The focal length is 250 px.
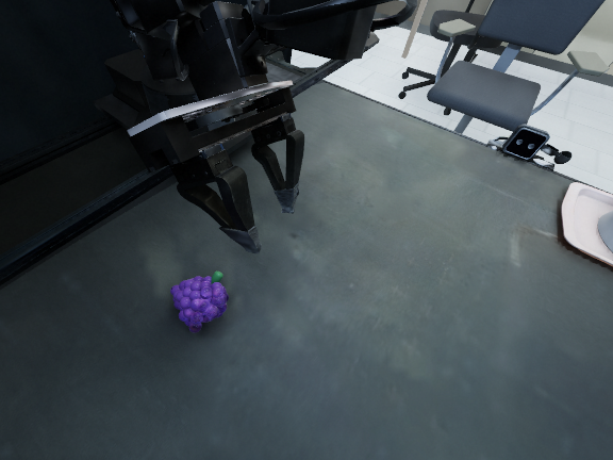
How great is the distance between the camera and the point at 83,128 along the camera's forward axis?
40.2 centimetres

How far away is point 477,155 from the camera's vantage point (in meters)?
0.467

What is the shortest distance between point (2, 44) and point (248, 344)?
539 mm

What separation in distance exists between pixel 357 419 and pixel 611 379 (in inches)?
10.46

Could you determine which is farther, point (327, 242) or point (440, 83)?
point (440, 83)

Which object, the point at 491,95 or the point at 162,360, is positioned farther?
the point at 491,95

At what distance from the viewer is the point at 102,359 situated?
23.3cm

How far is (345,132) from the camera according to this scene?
1.566ft

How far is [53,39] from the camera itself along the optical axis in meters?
0.388

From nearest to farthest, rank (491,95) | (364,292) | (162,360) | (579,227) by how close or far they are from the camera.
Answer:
(162,360)
(364,292)
(579,227)
(491,95)

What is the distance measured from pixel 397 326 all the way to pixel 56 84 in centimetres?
65.9

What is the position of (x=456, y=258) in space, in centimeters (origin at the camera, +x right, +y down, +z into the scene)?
(19.4, 3.7, 33.8)

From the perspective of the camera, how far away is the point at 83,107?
0.463m

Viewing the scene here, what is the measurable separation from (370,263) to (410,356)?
10.8cm

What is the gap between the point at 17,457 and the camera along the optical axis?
189 millimetres

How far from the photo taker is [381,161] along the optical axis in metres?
0.438

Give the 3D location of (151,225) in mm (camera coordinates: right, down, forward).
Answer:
(-210, -6, 324)
